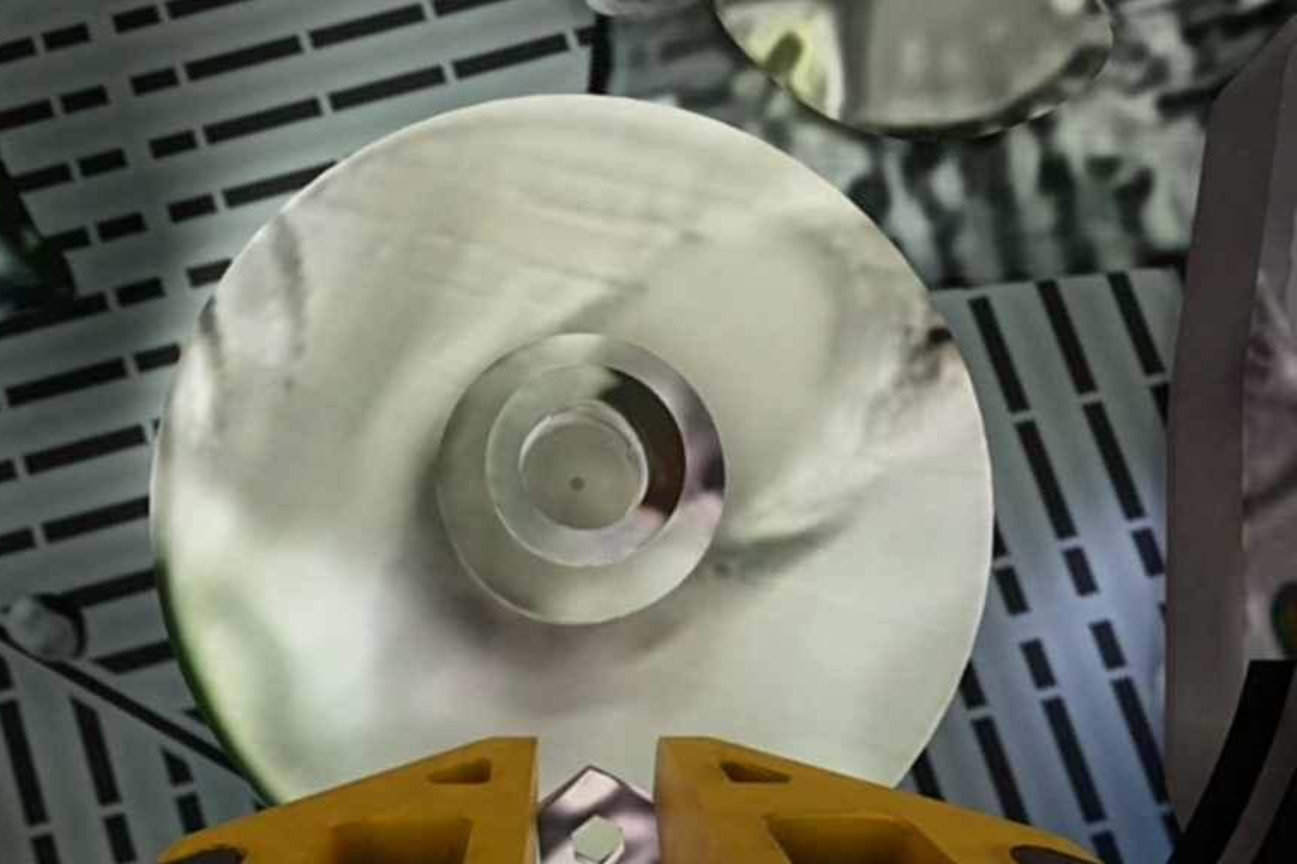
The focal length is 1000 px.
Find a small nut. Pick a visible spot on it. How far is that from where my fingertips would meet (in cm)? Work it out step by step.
Where the fingertips would meet: pixel (595, 783), depth: about 10.1 cm
Small nut: pixel (570, 809), depth: about 9.8 cm
Ahead = object depth - fingertip depth = 9.8 - 10.1 = -0.3 cm
Right of the fingertips: about -0.3 cm
Down from the fingertips: about 0.2 cm
Total distance = sqrt(ahead^2 + right^2 + down^2) = sqrt((-0.3)^2 + (-0.3)^2 + 0.2^2) = 0.5 cm
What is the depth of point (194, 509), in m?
0.160
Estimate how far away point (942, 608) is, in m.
0.158
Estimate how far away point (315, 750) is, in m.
0.156
